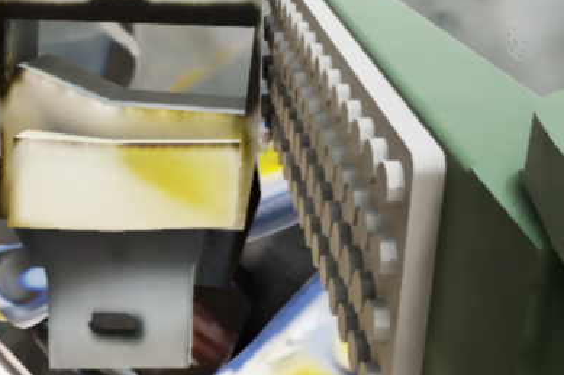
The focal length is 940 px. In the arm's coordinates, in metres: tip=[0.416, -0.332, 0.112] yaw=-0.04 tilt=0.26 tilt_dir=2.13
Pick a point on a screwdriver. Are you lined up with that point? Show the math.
Screwdriver: at (276, 371)
Where the gripper would land: (200, 23)
Offset right in the picture ≈ 0.018 m
Offset up in the picture ≈ -0.074 m
Picture right, in the arm's axes = (cos(yaw), sin(yaw)) = (cos(-0.04), sin(-0.04)) = (0.999, -0.040)
Picture up, in the arm's axes = (-sin(yaw), cos(yaw)) = (0.040, 0.999)
Move = offset right × picture right + offset up × picture up = 0.018 × (0.999, -0.040) + (-0.074) × (0.040, 0.999) = (0.015, -0.075) m
Goal = tip + move = (0.416, -0.332) + (0.015, -0.075) = (0.431, -0.407) m
Distance to move = √(0.015² + (-0.075)²) = 0.076 m
Lined up (within 0.02 m)? 0.076 ≥ 0.02, so no
